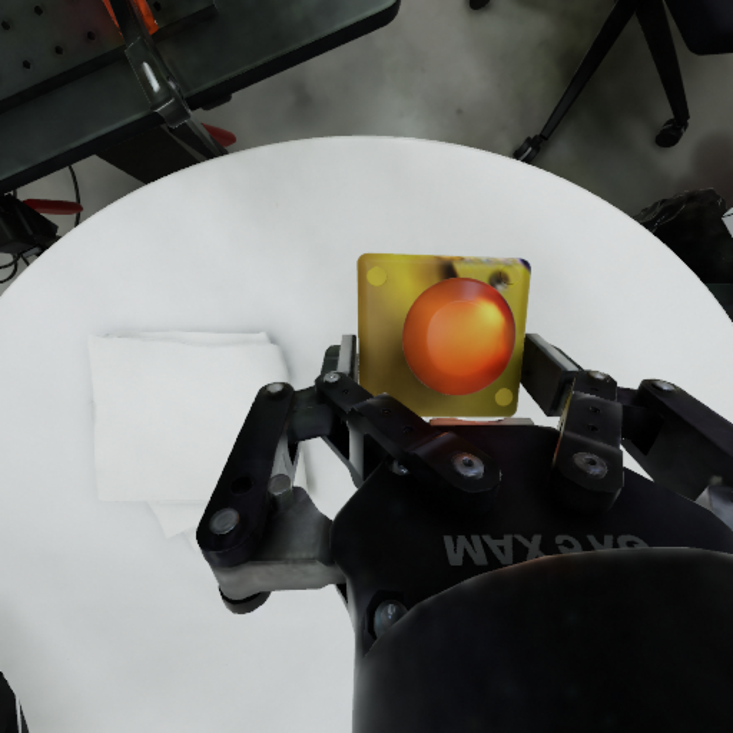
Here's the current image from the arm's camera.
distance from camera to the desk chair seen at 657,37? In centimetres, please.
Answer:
80.1 centimetres
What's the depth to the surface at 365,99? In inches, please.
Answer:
36.3 inches
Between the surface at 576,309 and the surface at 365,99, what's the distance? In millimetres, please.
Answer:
955 millimetres
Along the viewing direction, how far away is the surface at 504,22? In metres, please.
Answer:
0.902 metres
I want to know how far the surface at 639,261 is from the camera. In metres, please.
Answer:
0.296 metres
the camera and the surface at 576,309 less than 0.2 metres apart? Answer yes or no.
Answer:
No
